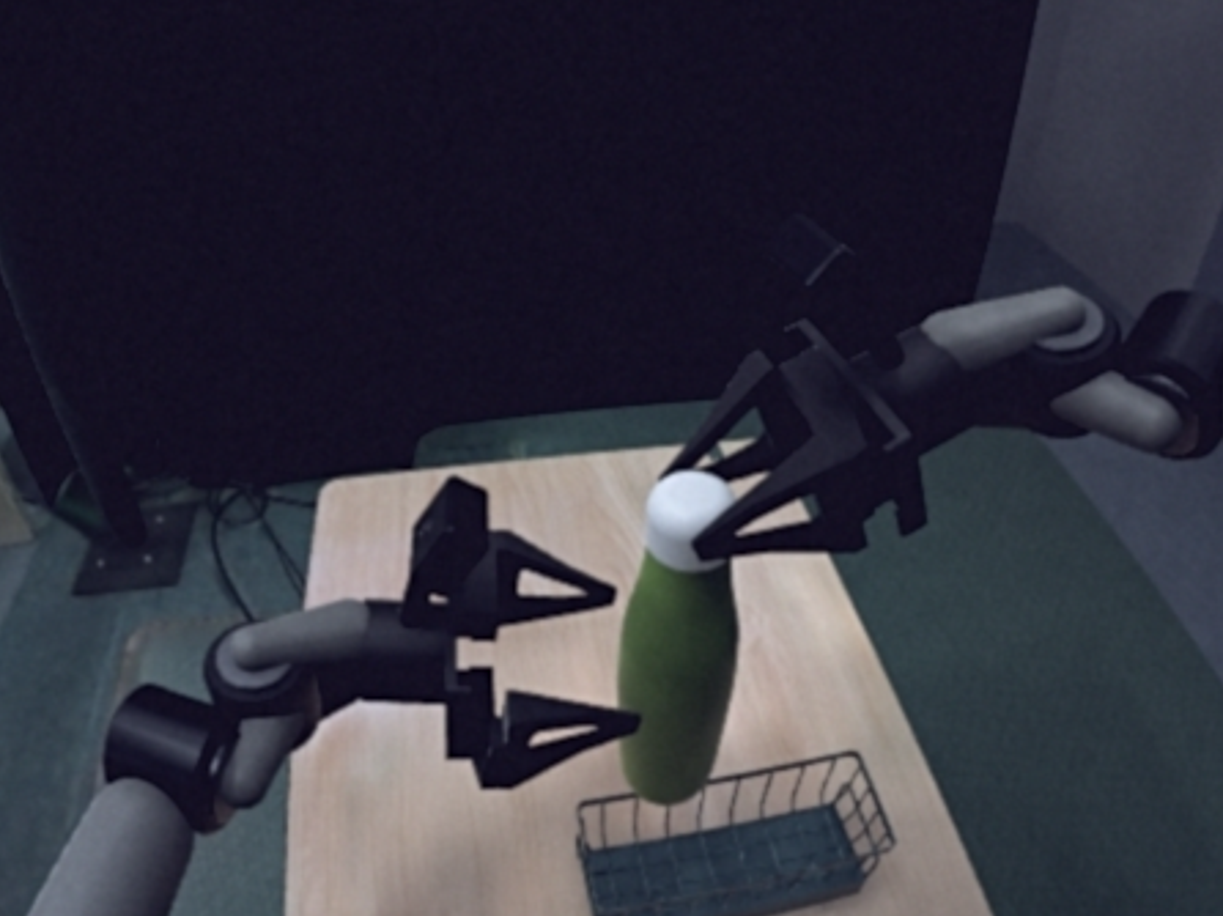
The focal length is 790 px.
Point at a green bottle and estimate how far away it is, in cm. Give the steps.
Location: (678, 703)
Edges: (616, 670), (734, 689)
Size in pixels = √((734 − 616)² + (689 − 670)²) = 120 px
Physical size ≈ 6.7 cm
Distance = focal length × physical size / size in pixels = 790 × 6.7 / 120 = 44.1 cm
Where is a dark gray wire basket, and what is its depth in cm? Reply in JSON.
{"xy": [802, 840], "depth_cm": 63.2}
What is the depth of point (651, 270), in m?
2.00
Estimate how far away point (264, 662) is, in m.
0.34
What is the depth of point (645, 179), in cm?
181.5
